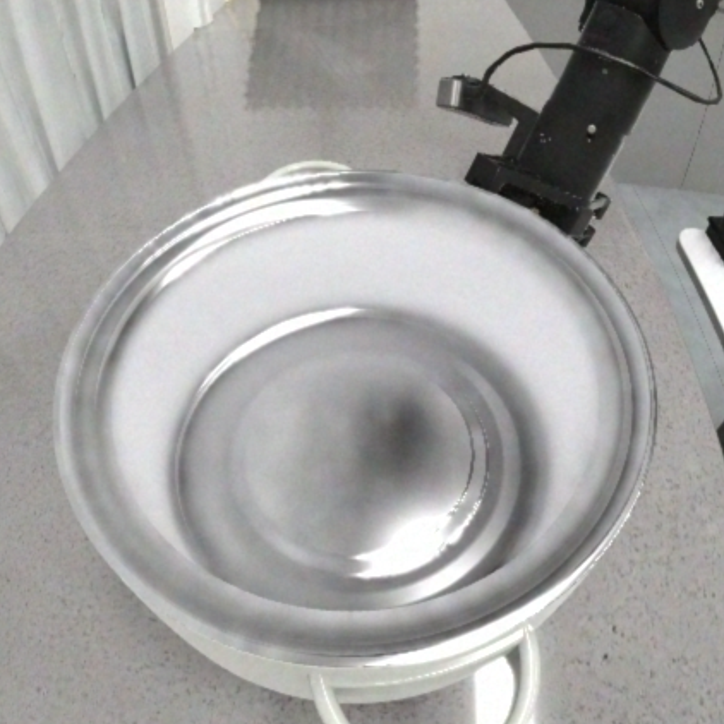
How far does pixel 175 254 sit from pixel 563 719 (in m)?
0.301

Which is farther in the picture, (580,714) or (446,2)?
(446,2)

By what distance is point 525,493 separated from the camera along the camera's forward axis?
253 millimetres

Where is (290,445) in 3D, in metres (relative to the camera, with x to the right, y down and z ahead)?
(-0.035, 0.042, 0.268)

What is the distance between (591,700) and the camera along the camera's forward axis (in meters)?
0.225

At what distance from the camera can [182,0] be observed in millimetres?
831

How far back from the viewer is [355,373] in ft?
0.974

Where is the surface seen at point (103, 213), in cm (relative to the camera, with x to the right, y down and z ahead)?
(-26.0, -14.5, 49.0)

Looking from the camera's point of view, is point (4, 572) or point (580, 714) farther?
point (4, 572)

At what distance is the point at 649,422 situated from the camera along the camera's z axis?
17.4 cm

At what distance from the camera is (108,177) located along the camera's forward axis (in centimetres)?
53.5

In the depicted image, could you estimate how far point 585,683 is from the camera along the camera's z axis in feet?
0.759

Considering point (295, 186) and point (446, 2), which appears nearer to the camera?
point (295, 186)

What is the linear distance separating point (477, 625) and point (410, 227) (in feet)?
0.656

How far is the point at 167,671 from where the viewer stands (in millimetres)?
240

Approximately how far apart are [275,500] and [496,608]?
0.131 m

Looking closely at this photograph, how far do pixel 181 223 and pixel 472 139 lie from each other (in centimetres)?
41.2
